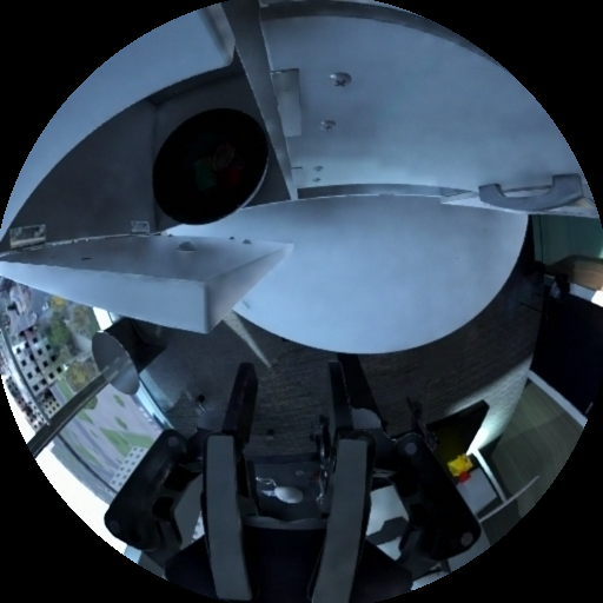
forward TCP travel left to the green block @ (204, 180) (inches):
9.1
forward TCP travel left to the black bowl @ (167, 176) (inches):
9.0
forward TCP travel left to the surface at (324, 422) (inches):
4.8
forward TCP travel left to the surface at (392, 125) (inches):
1.1
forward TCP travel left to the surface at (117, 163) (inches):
7.4
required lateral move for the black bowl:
left
